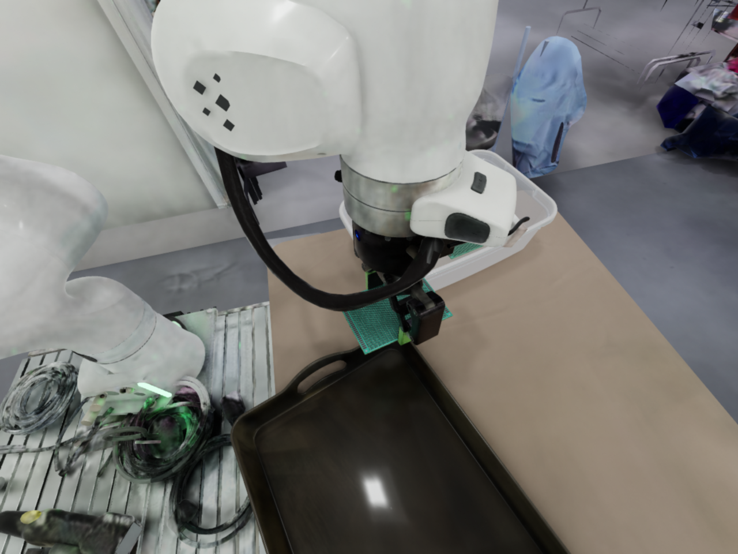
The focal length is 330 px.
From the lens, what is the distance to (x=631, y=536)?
1.228ft

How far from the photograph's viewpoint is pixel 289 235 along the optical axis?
6.299 ft

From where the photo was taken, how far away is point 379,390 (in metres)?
0.48

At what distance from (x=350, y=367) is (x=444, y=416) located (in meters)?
0.15

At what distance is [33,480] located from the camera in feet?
1.85

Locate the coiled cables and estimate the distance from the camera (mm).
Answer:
(135, 480), 528 mm

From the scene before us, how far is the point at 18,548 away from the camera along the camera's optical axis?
20.02 inches

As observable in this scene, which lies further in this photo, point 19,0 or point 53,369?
point 19,0

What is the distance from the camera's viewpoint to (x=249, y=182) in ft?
6.57

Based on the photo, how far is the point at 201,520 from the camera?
0.52 metres

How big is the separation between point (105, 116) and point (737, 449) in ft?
7.54

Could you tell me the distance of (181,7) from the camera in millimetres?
144

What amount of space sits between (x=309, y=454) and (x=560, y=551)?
1.002 ft

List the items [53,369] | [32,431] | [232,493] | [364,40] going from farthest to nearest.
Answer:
[53,369], [32,431], [232,493], [364,40]

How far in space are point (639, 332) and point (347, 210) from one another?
0.53m

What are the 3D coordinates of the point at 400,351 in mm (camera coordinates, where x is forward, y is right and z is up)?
(517, 50, -118)

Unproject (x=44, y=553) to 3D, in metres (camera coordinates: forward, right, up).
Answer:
(0.503, -0.499, -0.425)

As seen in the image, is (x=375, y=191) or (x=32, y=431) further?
(x=32, y=431)
